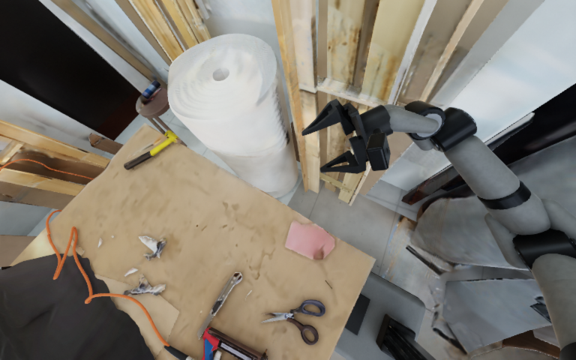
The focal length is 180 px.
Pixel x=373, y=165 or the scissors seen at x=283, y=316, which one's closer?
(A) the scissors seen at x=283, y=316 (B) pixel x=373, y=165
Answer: B
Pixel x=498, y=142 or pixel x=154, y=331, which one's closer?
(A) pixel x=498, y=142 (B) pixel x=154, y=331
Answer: B
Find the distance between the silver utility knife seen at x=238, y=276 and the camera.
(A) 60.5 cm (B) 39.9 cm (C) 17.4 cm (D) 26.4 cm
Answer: A
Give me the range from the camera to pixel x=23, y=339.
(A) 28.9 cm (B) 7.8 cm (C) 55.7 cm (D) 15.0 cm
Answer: C
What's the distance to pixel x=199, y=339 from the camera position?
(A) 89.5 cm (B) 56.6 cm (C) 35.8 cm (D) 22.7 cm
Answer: B
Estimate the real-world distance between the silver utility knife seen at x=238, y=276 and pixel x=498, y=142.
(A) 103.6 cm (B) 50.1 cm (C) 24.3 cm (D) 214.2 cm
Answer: A
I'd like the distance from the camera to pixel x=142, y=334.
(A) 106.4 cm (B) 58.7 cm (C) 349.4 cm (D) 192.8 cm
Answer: B
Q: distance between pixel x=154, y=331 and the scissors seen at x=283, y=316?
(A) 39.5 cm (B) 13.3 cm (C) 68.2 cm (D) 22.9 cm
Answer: A
